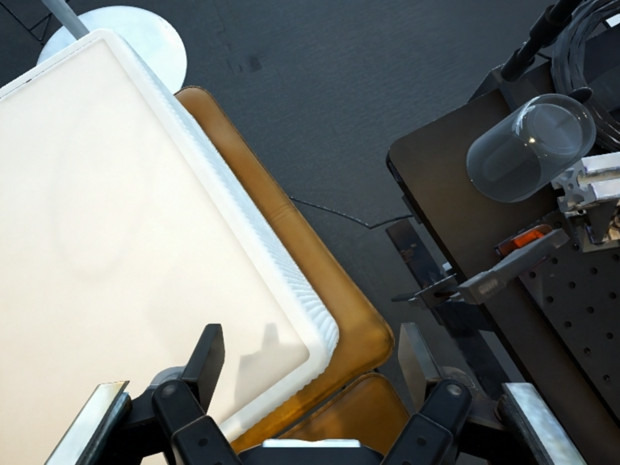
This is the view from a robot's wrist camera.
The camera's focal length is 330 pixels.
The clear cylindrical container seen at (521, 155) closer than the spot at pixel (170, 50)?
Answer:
yes
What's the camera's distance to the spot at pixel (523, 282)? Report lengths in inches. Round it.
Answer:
Its depth is about 12 in.
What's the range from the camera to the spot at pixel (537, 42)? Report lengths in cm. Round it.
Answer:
The depth is 29 cm.
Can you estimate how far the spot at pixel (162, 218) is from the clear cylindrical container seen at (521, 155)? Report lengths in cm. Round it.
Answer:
Estimated: 29 cm.
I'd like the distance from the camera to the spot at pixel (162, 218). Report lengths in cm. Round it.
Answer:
That's 26 cm.
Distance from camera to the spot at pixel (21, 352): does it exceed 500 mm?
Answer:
no
